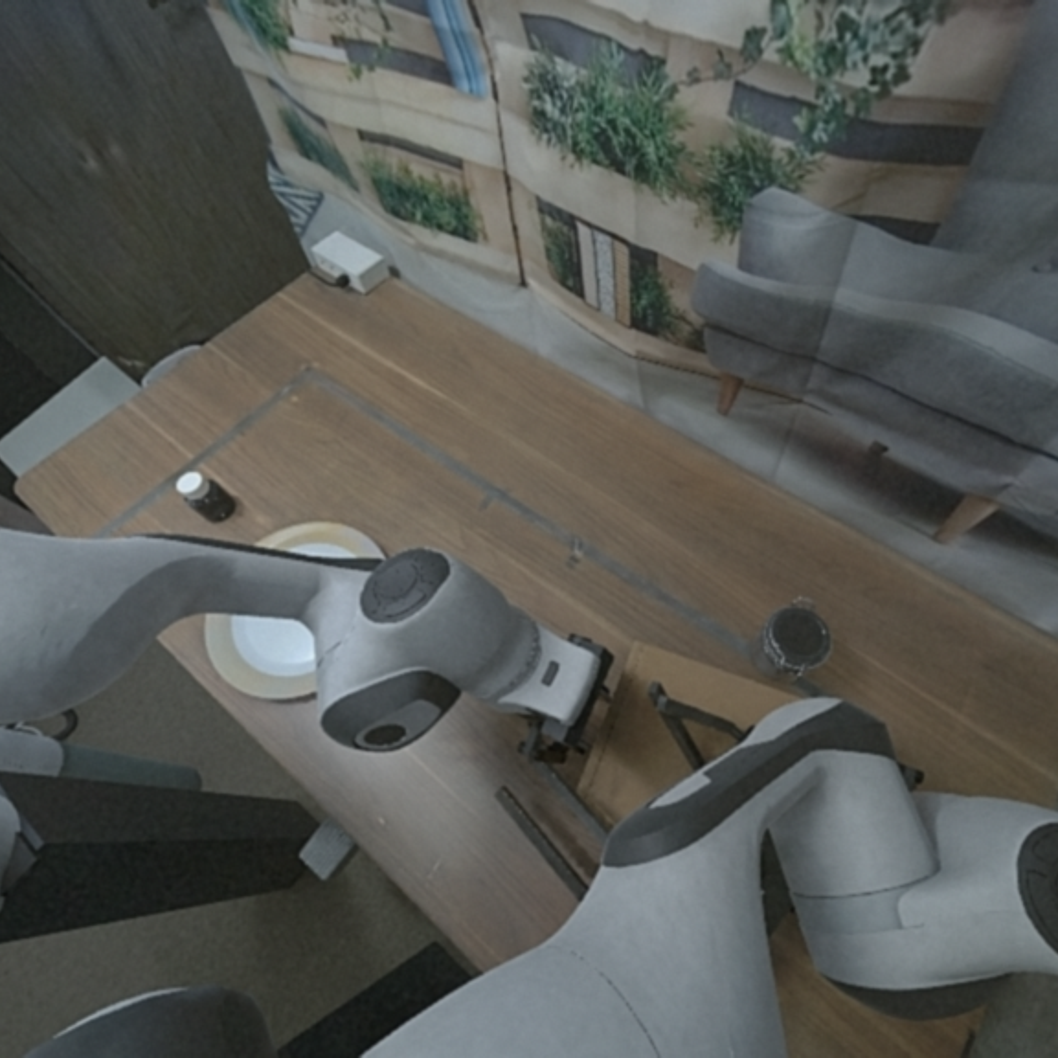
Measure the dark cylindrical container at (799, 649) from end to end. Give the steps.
Physical span ≈ 10.5 cm
Edges: (754, 663), (824, 624)
Span in pixels = √((824 − 754)² + (663 − 624)²) = 80 px
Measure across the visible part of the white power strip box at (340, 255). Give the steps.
Physical span ≈ 15.1 cm
Edges: (317, 242), (383, 281)
Span in pixels = √((383 − 317)² + (281 − 242)²) = 77 px
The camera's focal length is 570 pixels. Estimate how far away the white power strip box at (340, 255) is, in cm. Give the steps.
Distance from the camera = focal length × physical span ÷ span in pixels = 570 × 15.1 ÷ 77 = 111.8 cm
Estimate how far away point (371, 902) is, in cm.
139.0
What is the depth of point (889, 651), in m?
0.758
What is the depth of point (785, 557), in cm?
82.7
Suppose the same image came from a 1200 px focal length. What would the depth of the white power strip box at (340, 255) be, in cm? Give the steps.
Distance from the camera = focal length × physical span ÷ span in pixels = 1200 × 15.1 ÷ 77 = 235.3 cm
